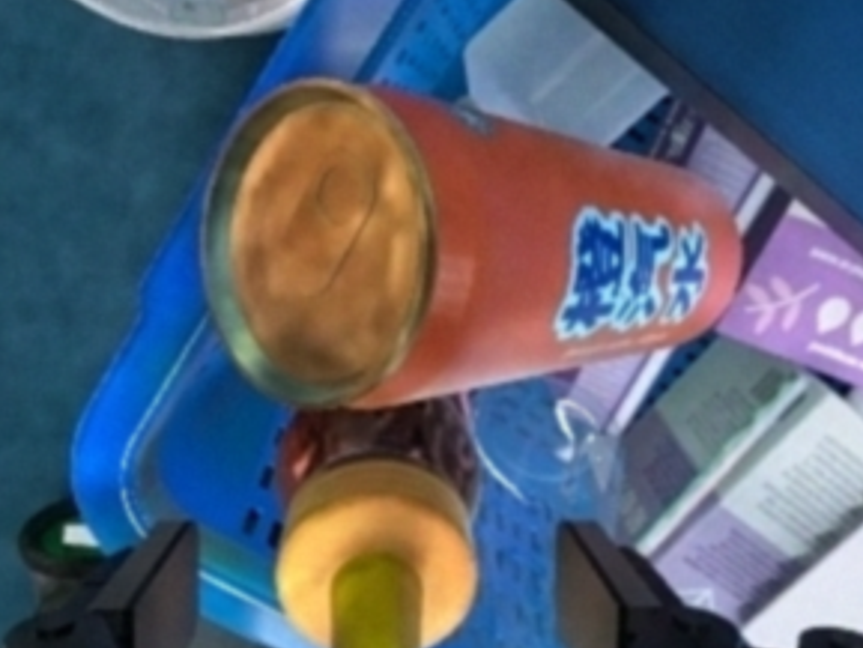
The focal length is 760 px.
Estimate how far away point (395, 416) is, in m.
0.172
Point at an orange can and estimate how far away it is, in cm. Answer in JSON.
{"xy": [494, 258], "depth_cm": 11.7}
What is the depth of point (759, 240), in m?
0.228
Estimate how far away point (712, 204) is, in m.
0.203
